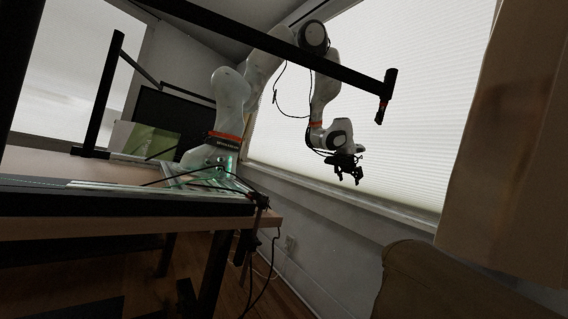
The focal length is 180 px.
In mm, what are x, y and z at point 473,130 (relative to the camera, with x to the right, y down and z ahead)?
(605, -93, 561)

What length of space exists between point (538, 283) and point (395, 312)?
38.6cm

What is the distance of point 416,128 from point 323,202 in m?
0.639

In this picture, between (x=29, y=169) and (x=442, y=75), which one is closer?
(x=29, y=169)

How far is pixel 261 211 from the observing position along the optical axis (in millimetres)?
453

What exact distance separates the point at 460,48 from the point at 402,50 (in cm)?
24.1

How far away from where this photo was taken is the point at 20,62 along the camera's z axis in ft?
0.753

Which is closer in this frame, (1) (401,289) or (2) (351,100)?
(1) (401,289)

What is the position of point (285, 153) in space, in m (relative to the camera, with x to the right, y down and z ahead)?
(0.012, -0.054, 1.489)

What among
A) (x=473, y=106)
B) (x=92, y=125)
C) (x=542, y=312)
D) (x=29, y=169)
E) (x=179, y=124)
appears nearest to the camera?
(x=542, y=312)

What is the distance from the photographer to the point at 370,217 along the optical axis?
0.895 m

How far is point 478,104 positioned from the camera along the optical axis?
1.862 feet

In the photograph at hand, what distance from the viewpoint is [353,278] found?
99.3 cm

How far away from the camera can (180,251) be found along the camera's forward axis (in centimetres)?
137.1

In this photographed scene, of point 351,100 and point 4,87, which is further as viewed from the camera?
point 351,100

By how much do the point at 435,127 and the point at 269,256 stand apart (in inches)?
58.06

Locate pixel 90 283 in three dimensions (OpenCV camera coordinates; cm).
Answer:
(-101.9, 65.6, 92.6)

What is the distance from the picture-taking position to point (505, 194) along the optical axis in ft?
1.527

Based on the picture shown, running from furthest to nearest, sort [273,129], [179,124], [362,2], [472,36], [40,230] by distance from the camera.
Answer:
[179,124] > [273,129] > [362,2] > [472,36] > [40,230]

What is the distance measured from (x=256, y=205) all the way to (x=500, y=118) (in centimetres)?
74.3

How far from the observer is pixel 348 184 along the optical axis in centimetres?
100.5

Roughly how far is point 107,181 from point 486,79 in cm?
117.3

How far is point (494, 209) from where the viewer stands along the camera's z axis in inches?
18.60
